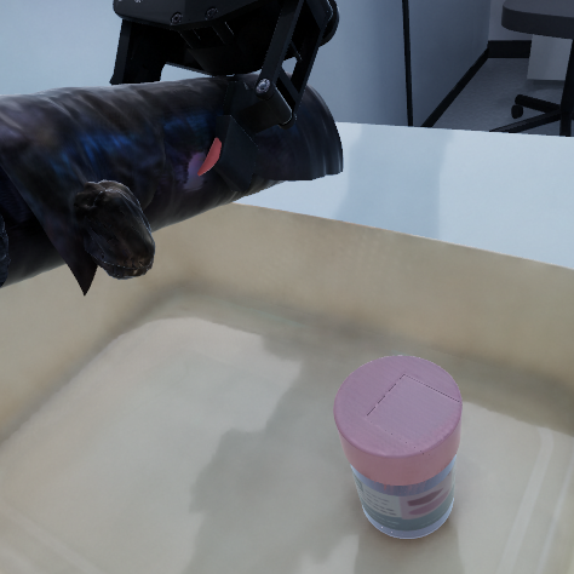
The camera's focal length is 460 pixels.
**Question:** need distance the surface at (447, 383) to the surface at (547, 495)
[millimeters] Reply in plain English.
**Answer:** 95 mm or so.

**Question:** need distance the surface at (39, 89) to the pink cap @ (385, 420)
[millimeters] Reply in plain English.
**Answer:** 460 mm or so.

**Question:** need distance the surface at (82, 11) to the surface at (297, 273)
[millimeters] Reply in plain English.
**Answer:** 349 mm or so.

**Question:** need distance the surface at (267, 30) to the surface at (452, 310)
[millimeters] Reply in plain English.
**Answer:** 159 mm or so.

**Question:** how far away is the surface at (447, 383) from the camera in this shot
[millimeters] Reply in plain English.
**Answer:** The surface at (447, 383) sits about 169 mm away.

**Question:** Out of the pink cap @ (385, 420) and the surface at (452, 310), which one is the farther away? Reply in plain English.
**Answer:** The surface at (452, 310) is farther.

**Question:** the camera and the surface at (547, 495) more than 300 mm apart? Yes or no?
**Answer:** no

